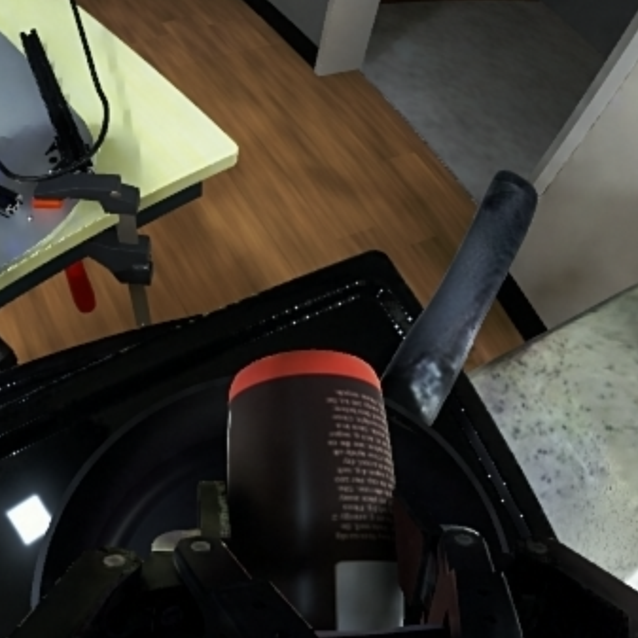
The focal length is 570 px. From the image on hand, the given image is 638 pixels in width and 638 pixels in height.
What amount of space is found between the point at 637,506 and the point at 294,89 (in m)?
1.759

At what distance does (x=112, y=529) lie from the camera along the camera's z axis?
9.98 inches

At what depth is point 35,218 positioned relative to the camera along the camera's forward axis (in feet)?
1.455

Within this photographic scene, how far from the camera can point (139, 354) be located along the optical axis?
0.315 meters

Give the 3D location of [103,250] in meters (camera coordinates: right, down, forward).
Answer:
(-0.201, -0.070, 0.511)

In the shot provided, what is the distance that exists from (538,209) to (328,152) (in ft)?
2.238

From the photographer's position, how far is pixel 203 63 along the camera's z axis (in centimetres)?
185.8

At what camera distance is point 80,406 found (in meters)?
0.295

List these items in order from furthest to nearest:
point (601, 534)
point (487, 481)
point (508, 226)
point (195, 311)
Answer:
point (195, 311) > point (601, 534) > point (487, 481) > point (508, 226)

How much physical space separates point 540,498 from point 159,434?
11.35 inches

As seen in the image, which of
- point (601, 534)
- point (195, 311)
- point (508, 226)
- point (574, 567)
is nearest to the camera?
point (574, 567)

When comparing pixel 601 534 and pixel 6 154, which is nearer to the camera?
pixel 601 534

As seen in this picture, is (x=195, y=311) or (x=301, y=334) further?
(x=195, y=311)

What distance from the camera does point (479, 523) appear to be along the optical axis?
0.226 meters

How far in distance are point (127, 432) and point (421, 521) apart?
4.87 inches

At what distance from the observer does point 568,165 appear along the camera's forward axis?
119.8cm

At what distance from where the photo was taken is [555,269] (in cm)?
135.3

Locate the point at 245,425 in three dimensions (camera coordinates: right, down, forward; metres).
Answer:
(-0.021, 0.030, 0.160)

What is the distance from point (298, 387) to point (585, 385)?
36.6 centimetres

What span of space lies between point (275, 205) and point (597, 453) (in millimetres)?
1287

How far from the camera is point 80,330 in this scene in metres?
1.288

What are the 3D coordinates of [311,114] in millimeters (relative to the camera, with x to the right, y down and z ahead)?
(-8, -677, 1806)

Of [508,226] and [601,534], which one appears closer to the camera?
[508,226]
